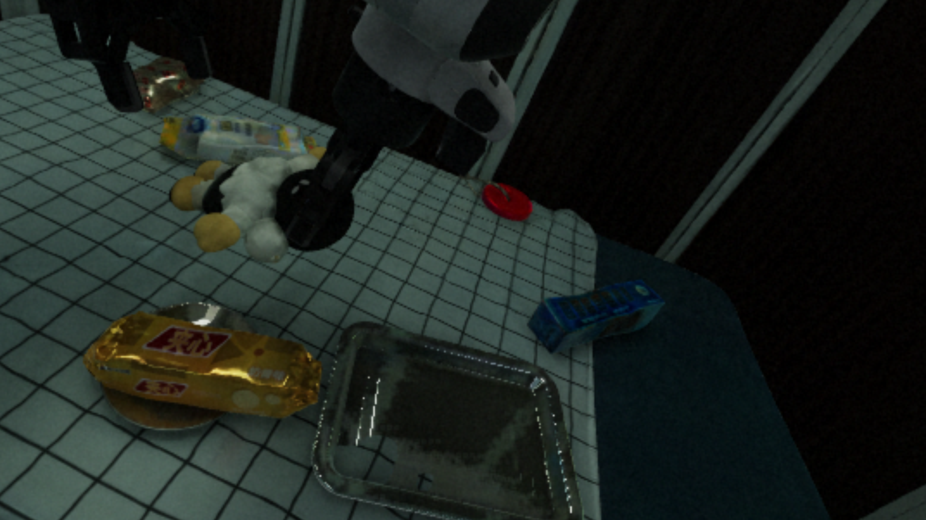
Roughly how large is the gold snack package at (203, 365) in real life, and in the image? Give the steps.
Physical size ≈ 18.6 cm
Opposite edges: (91, 344), (319, 388)
Apparent size = sqrt((319 - 91)^2 + (388 - 344)^2) = 232 px
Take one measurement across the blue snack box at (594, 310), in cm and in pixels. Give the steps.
Physical size ≈ 6.4 cm
Opposite edges: (589, 292), (602, 338)
Apparent size = sqrt((602 - 589)^2 + (338 - 292)^2) = 48 px
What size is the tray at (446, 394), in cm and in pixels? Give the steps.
Physical size ≈ 24.7 cm
Opposite edges: (324, 401), (573, 462)
Apparent size = sqrt((573 - 324)^2 + (462 - 401)^2) = 256 px
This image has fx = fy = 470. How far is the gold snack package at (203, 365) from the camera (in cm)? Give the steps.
Distance from the camera = focal length * physical size / apparent size = 470 * 18.6 / 232 = 37.7 cm
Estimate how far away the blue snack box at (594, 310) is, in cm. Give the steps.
Distance from the camera = focal length * physical size / apparent size = 470 * 6.4 / 48 = 62.7 cm
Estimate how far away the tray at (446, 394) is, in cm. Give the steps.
Distance from the camera = focal length * physical size / apparent size = 470 * 24.7 / 256 = 45.3 cm
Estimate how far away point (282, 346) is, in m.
0.41
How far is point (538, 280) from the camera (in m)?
0.69
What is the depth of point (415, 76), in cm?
30.4
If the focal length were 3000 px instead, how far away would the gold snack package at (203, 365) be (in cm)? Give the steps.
Distance from the camera = focal length * physical size / apparent size = 3000 * 18.6 / 232 = 240.5 cm
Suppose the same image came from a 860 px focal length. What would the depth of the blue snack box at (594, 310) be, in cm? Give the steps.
Distance from the camera = focal length * physical size / apparent size = 860 * 6.4 / 48 = 114.7 cm
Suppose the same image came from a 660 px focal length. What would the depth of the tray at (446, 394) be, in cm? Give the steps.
Distance from the camera = focal length * physical size / apparent size = 660 * 24.7 / 256 = 63.7 cm
